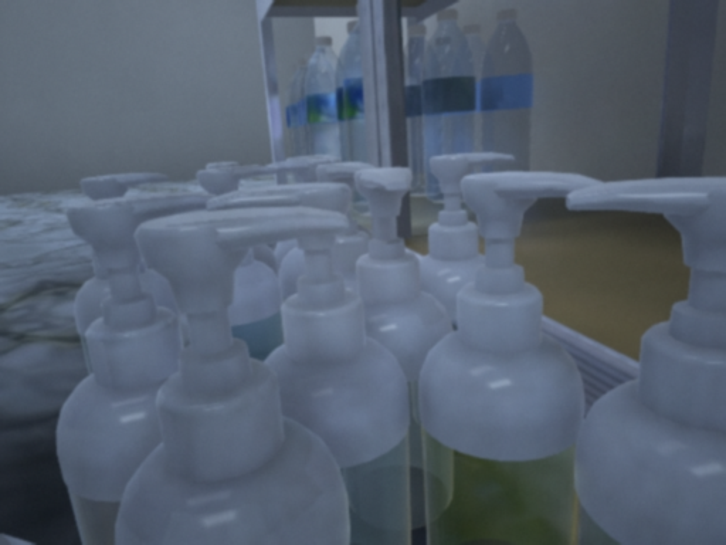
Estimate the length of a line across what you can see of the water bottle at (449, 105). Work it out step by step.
True size ~ 7.9 cm
Edges: (422, 105), (476, 105)
Apparent size = 476 - 422 = 54 px
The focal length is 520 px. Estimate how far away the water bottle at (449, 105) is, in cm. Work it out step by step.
Depth = focal length * true size / apparent size = 520 * 7.9 / 54 = 76.1 cm
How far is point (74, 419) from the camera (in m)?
0.15
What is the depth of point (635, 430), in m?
0.12
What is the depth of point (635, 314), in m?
0.32
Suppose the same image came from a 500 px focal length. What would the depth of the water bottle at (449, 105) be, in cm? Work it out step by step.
Depth = focal length * true size / apparent size = 500 * 7.9 / 54 = 73.1 cm
